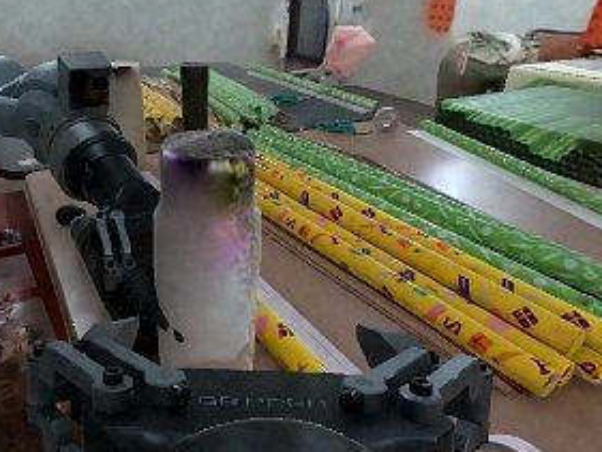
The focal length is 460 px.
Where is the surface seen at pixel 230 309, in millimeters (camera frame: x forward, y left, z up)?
(284, 46, -52)

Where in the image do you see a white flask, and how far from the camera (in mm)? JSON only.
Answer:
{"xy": [196, 270], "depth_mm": 264}

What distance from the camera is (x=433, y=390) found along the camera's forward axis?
0.125 m

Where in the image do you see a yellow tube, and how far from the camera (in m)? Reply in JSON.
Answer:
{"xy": [474, 292], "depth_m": 0.544}

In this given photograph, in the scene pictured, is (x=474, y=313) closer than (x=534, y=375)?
No

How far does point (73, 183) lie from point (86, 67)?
0.324ft

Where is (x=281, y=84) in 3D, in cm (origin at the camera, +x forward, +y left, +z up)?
(165.0, 8.0, 50.9)

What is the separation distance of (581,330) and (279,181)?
0.431 metres

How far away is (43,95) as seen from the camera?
0.395 metres

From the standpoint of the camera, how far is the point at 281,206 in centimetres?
70.8

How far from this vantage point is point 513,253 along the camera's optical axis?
63.9 cm

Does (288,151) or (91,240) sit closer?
(91,240)

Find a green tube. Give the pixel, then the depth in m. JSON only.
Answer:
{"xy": [339, 95], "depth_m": 1.462}

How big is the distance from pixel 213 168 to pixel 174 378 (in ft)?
0.471

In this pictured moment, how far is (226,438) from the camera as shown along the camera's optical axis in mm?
85

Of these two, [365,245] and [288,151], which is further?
[288,151]

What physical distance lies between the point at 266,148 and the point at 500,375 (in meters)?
0.547

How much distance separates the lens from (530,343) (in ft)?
1.649

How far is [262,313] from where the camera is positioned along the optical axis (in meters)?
0.485

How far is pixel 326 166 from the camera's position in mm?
823
